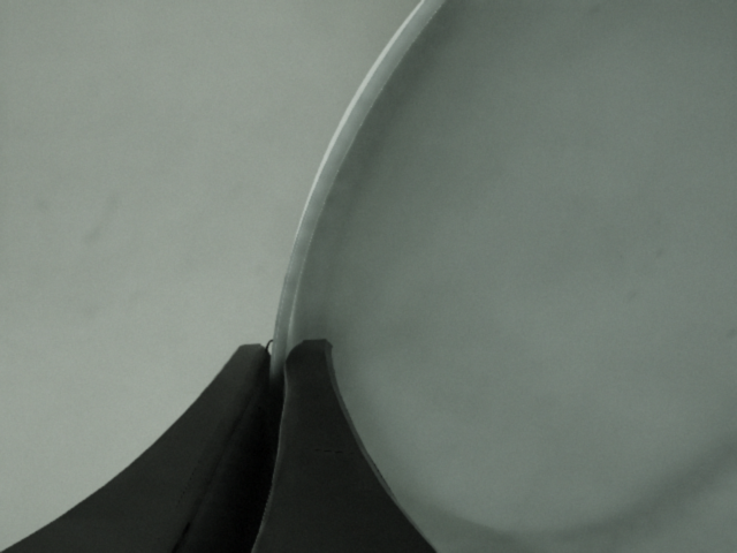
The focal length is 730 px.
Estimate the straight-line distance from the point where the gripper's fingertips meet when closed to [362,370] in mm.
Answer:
23

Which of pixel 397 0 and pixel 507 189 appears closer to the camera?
pixel 507 189

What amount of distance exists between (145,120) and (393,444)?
0.324 feet

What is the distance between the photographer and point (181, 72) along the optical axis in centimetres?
17.8

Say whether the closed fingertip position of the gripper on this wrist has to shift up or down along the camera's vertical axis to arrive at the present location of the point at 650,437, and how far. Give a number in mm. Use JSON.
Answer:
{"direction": "down", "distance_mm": 22}

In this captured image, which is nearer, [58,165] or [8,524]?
[58,165]

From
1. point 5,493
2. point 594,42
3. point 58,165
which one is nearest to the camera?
point 594,42

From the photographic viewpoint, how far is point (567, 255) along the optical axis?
0.493 ft

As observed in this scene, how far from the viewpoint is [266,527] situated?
7.2 centimetres

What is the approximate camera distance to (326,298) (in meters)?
0.132

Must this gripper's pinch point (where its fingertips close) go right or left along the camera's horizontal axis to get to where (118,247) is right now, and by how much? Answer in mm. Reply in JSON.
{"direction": "left", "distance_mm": 52}

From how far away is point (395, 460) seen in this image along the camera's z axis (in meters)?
0.158

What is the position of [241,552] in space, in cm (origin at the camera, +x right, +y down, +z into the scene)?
(-1.7, 3.7, 9.8)

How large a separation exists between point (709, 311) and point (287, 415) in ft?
0.410

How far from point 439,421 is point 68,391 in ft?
0.364

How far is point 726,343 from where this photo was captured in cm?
18.7

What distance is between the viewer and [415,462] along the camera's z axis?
160 millimetres

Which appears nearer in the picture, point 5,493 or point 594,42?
point 594,42

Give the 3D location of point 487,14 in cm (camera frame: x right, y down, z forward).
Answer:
(2.0, -4.3, 12.0)

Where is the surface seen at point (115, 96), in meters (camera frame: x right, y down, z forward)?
(-0.061, -0.043, 0.175)

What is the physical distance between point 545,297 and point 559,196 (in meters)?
0.023

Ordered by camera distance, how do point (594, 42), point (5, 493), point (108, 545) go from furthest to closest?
point (5, 493) → point (594, 42) → point (108, 545)

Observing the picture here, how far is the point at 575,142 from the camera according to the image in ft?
0.455

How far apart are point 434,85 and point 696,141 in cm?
6.4

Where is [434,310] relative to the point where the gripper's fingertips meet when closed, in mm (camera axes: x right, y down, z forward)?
(27, -13, 19)

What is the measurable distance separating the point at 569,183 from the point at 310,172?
0.084 metres

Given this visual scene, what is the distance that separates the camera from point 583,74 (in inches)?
5.24
